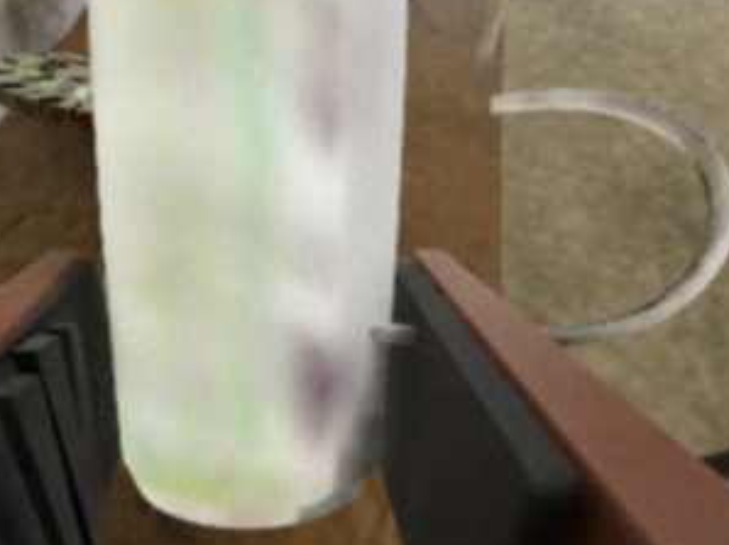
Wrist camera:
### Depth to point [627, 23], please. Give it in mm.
1422 mm.

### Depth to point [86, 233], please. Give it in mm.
251 mm.

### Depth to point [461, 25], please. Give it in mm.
422 mm.

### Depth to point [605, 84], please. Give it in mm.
1262 mm.

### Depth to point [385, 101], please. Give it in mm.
48 mm.

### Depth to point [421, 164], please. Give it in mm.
327 mm.

